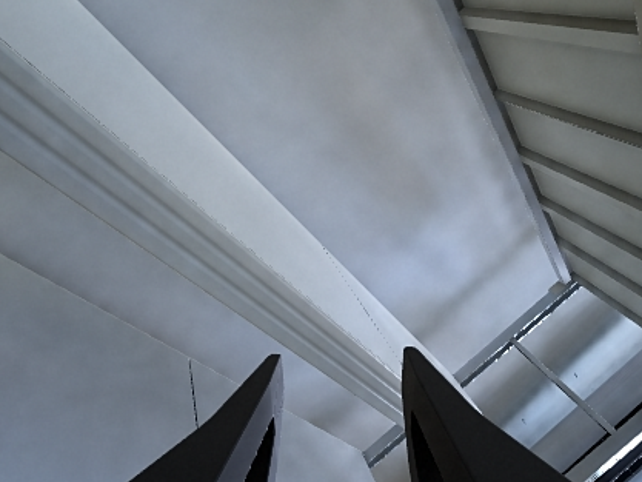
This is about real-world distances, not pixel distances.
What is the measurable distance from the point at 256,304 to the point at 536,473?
13.44 inches

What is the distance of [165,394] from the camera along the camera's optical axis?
765mm

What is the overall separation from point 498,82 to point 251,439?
2.903ft

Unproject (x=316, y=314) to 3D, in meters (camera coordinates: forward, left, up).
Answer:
(0.418, 0.002, -0.068)

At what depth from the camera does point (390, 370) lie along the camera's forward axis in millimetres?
505

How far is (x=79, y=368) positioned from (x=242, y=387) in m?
0.67

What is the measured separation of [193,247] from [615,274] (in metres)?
1.04

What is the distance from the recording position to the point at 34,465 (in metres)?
0.50

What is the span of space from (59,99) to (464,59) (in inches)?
27.32

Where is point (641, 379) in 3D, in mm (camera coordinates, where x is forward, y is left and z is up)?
(1544, -1193, -502)

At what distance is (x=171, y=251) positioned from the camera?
332 mm

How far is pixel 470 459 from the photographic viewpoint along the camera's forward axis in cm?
6.0

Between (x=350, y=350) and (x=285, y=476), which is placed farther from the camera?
(x=285, y=476)

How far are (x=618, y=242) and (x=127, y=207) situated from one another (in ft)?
3.05

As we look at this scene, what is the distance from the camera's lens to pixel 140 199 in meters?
0.30

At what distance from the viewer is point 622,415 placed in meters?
1.55

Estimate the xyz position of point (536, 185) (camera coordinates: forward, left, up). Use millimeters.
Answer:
(1000, -532, 142)

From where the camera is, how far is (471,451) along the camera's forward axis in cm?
6.2

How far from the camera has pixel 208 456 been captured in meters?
0.07
